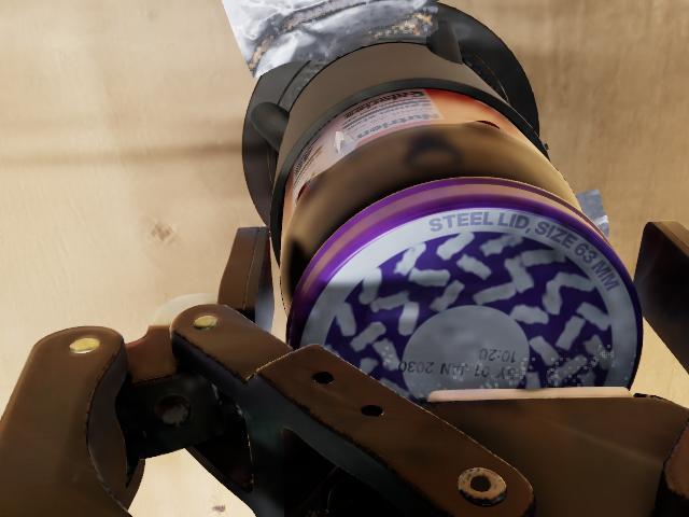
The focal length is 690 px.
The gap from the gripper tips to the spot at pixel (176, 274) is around 129 millimeters.
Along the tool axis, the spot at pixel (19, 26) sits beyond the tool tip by 83 millimeters.
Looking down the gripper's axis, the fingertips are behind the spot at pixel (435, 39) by 68 millimeters.
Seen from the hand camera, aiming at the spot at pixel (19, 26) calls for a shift up.
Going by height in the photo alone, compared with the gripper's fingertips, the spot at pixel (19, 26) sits higher.
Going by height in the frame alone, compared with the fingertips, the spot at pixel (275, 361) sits lower.
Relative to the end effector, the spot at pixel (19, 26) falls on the left.
